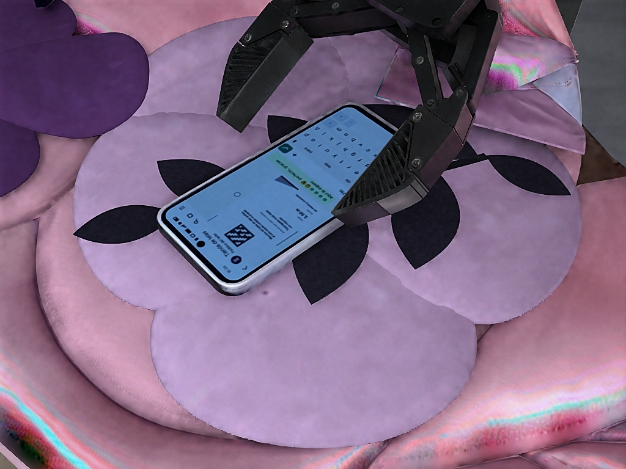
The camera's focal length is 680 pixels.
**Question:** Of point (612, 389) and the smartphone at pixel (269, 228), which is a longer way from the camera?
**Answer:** the smartphone at pixel (269, 228)

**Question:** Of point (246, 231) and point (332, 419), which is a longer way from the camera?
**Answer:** point (246, 231)

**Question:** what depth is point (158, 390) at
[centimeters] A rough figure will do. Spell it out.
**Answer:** thirty-four centimetres

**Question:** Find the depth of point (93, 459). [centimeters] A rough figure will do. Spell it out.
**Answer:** thirty-one centimetres

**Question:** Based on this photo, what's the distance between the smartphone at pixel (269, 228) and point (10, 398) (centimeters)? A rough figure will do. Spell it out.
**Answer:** sixteen centimetres

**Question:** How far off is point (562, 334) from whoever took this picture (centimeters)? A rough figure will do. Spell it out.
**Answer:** thirty-five centimetres

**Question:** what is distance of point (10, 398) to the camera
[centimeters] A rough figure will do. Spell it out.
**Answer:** thirty-three centimetres

